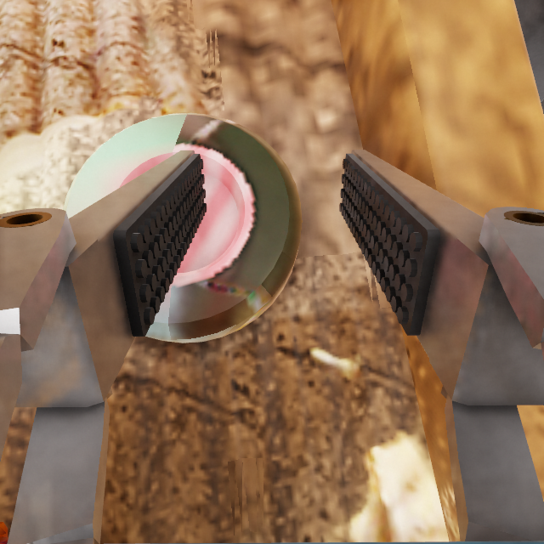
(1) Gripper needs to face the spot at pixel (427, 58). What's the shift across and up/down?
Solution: right: 2.1 inches, then up: 1.5 inches
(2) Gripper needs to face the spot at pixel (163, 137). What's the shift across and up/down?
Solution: left: 1.6 inches, then up: 0.5 inches
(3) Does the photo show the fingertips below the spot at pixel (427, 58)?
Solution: yes
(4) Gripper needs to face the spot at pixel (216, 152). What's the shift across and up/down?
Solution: left: 0.8 inches, then up: 0.3 inches
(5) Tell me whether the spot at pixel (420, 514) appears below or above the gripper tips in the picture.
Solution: below
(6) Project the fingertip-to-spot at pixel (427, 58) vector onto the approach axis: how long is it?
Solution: 0.9 inches
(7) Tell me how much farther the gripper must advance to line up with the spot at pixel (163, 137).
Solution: 0.9 inches
